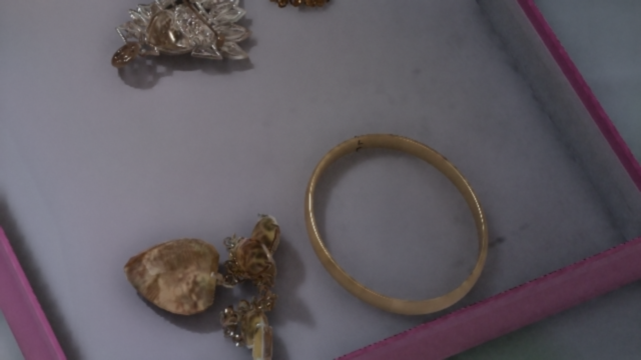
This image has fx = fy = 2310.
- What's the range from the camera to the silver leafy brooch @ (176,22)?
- 75.6 cm
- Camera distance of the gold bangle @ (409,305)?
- 71.0 cm
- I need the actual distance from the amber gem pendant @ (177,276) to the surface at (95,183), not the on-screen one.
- 4.8 cm
